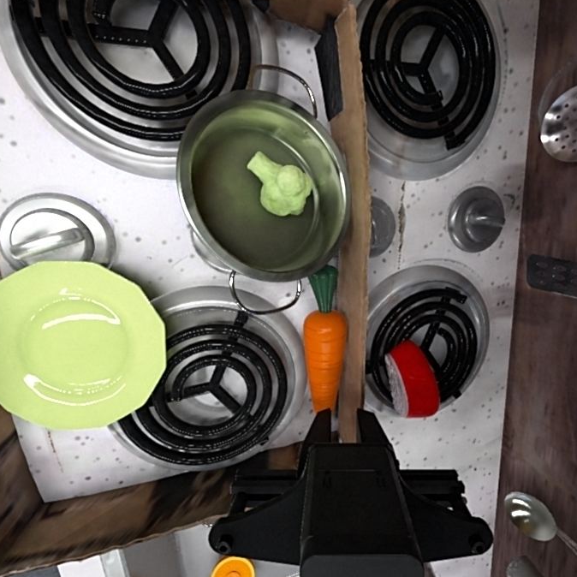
Operator: What's the approach distance from the fingertips to the dark grey slotted spatula at (x=532, y=276) (centimetres)? Reply in plain English.
Robot: Approx. 5.7 cm.
Operator: Quick one: fingertip distance to the orange carrot at (x=330, y=340) (centimetres)? Reply in plain English.
Robot: Looks like 5.5 cm.
Operator: If the end effector travels 4 cm straight along where it's pointed, does it stop short of the orange at (x=238, y=574)?
Robot: yes
Operator: How far to the left or right of where the gripper is pointing is the orange at (x=238, y=574) (centimetres)? Reply in plain English.
Robot: I'd say 9.9 cm left.
Operator: Checking alignment with the dark grey slotted spatula at (x=532, y=276): does the arm go left or right? Reply in plain English.
Robot: That's right.
